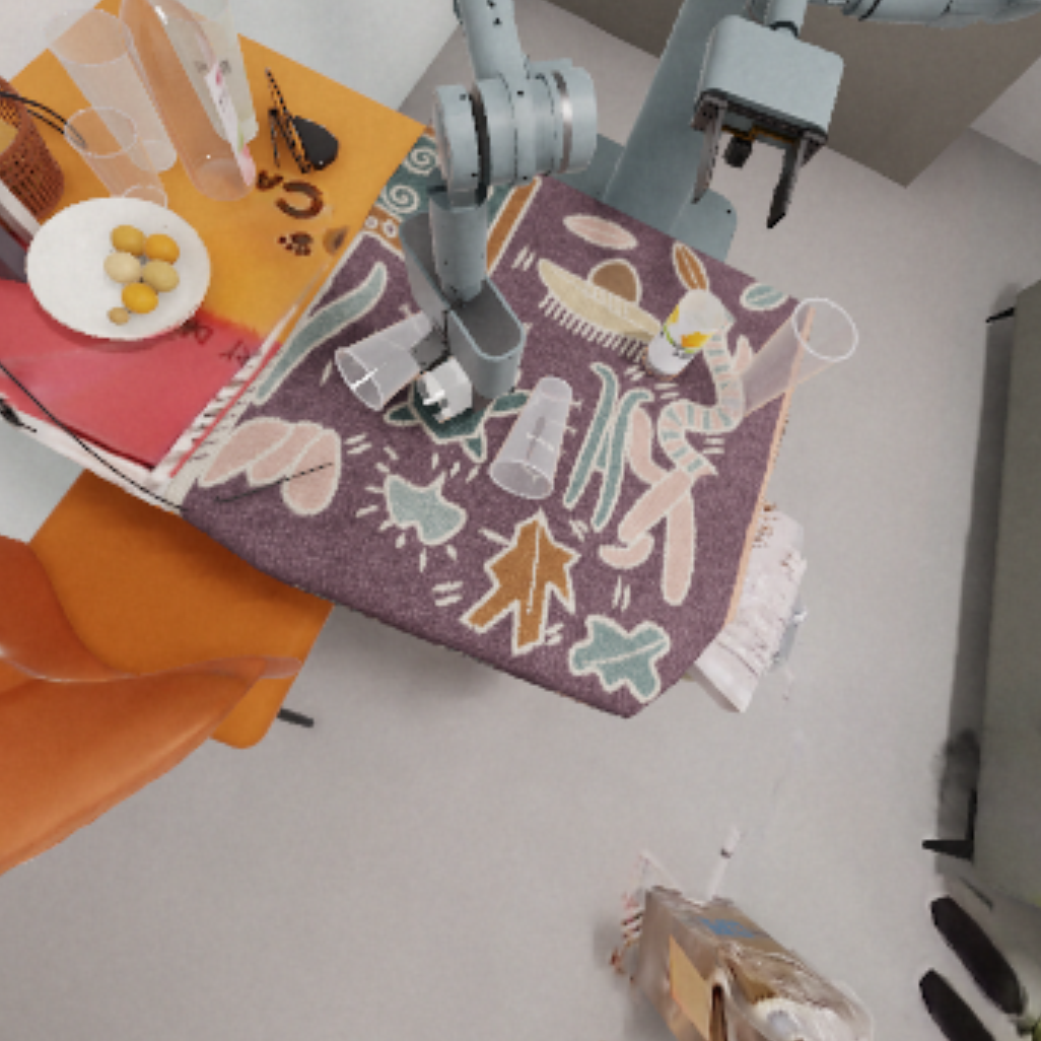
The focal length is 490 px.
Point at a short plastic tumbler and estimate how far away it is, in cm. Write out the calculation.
Location: (105, 147)
Edge pixels: (97, 178), (143, 141)
Size in pixels = √((143 − 97)² + (178 − 141)²) = 59 px
True size ≈ 6.9 cm
Distance from the camera = focal length × true size / size in pixels = 490 × 6.9 / 59 = 57.3 cm
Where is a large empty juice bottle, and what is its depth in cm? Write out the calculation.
Location: (162, 68)
Edge pixels: (152, 102), (218, 69)
Size in pixels = √((218 − 152)² + (102 − 69)²) = 74 px
True size ≈ 8.1 cm
Distance from the camera = focal length × true size / size in pixels = 490 × 8.1 / 74 = 53.6 cm
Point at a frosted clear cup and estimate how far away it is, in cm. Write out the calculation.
Location: (543, 427)
Edge pixels: (517, 495), (543, 377)
Size in pixels = √((543 − 517)² + (495 − 377)²) = 121 px
True size ≈ 14.9 cm
Distance from the camera = focal length × true size / size in pixels = 490 × 14.9 / 121 = 60.3 cm
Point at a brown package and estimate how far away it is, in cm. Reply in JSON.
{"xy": [698, 969], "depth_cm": 94.2}
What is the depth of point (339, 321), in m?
0.63
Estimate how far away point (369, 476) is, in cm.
58.9
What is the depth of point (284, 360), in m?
0.60
